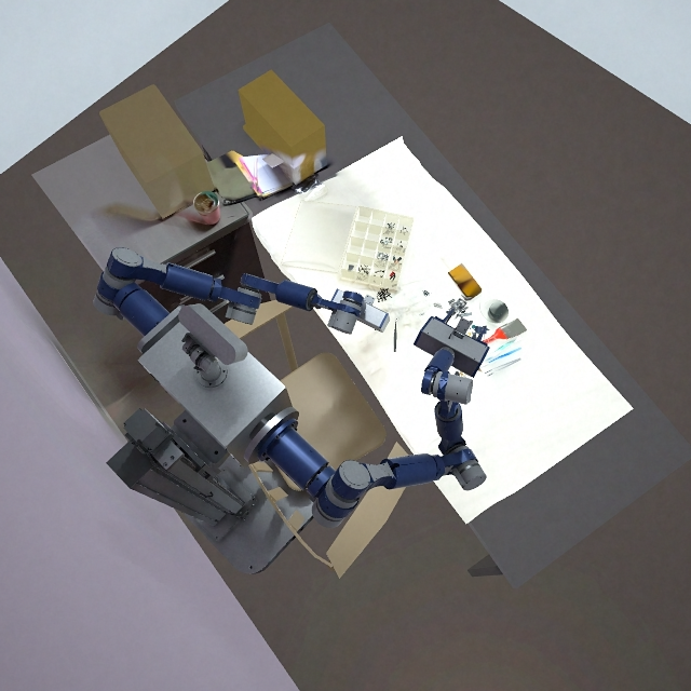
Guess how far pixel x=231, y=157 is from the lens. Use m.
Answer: approx. 2.20 meters
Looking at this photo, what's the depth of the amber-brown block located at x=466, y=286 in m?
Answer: approx. 2.02 meters
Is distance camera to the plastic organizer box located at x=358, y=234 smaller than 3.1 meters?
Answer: yes
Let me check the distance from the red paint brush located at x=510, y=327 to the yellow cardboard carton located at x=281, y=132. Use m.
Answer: approx. 0.93 meters
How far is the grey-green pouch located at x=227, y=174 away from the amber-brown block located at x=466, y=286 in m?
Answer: approx. 0.88 meters
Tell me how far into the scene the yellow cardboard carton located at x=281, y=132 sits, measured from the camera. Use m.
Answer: approx. 2.00 meters
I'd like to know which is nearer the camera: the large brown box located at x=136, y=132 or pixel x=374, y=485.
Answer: pixel x=374, y=485
